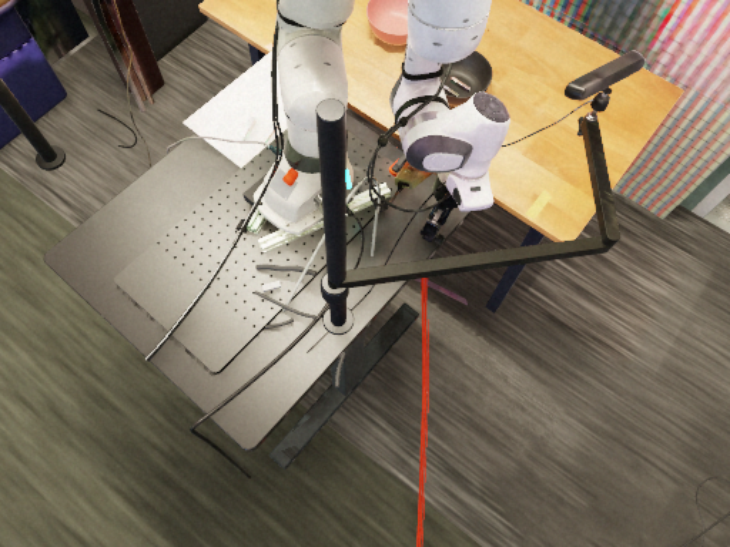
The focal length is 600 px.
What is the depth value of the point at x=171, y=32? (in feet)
8.2 feet or so.

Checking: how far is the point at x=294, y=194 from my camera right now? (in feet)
3.9 feet, roughly.

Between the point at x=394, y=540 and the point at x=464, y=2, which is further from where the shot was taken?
The point at x=394, y=540 is further away.

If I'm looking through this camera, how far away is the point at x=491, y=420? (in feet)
Roughly 6.3 feet.

